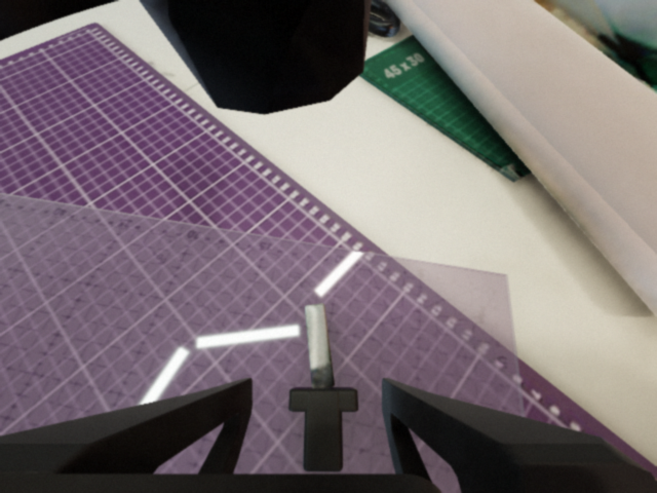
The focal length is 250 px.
Query: Is it the spot at pixel (105, 114) or the spot at pixel (648, 115) that's farther from the camera?
Result: The spot at pixel (105, 114).
Query: What distance separates the purple gridded cutting mat near (77, 114) from the camera? Report lengths in mm.
Result: 219 mm.
Query: Determine whether the spot at pixel (116, 89) or the spot at pixel (464, 229) is closer to the camera.
Result: The spot at pixel (464, 229).
Query: What is the direct line distance between the spot at pixel (412, 120) and the spot at pixel (648, 115)? Report lengths in mm.
Result: 140 mm.
Query: Give me the direct distance from the purple gridded cutting mat near (77, 114) to the spot at pixel (116, 89). Report lengths in mm.
Result: 40 mm.
